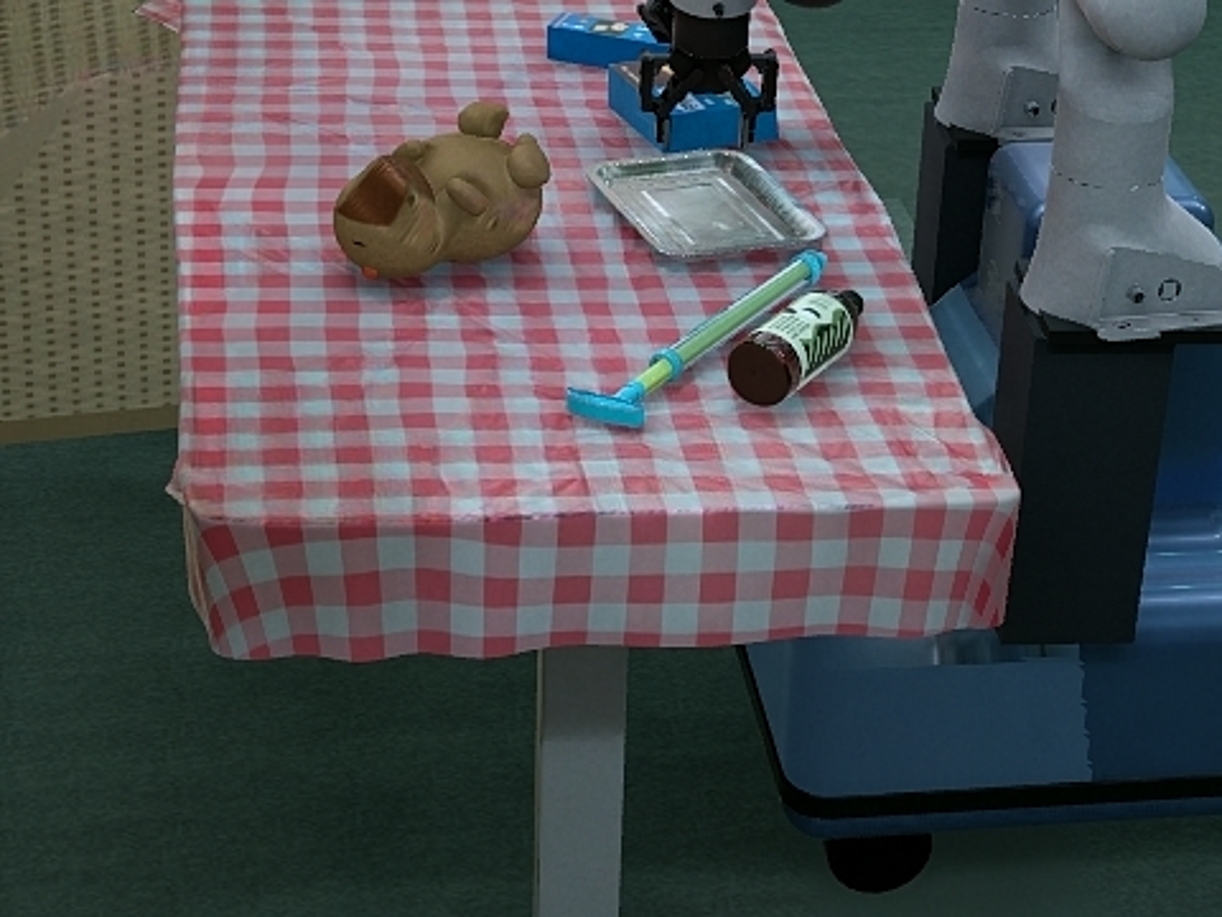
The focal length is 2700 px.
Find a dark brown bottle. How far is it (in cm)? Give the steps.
Location: (805, 334)
Opposite edges: (771, 318), (815, 374)
Apparent size = √((815 - 771)² + (374 - 318)²) = 71 px
True size ≈ 6.4 cm
Depth = focal length × true size / apparent size = 2700 × 6.4 / 71 = 243.4 cm
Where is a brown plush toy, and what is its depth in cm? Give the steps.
Location: (380, 210)
Opposite edges: (349, 259), (541, 147)
Apparent size = √((541 - 349)² + (259 - 147)²) = 222 px
True size ≈ 21.4 cm
Depth = focal length × true size / apparent size = 2700 × 21.4 / 222 = 260.3 cm
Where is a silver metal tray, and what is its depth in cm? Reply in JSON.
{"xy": [660, 202], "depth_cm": 282.4}
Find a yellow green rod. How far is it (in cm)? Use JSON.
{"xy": [627, 411], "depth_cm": 236.0}
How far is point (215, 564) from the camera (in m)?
2.213
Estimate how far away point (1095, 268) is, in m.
2.576
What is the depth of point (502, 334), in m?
2.527
